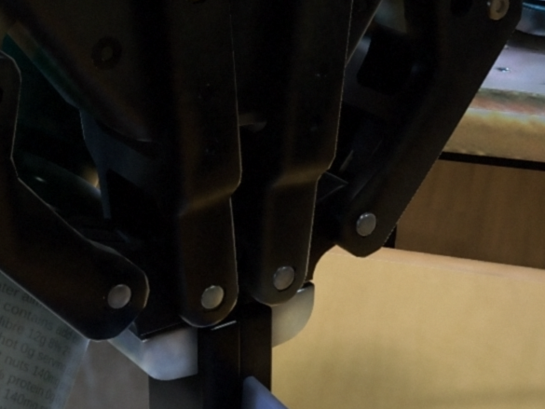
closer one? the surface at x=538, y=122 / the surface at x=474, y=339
The surface at x=474, y=339
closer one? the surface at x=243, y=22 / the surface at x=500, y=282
The surface at x=243, y=22
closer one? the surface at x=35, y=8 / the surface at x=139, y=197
The surface at x=35, y=8
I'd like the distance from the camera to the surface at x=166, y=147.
20.0cm
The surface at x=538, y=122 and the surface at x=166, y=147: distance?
44.9cm
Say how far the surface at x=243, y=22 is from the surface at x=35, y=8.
3.7cm
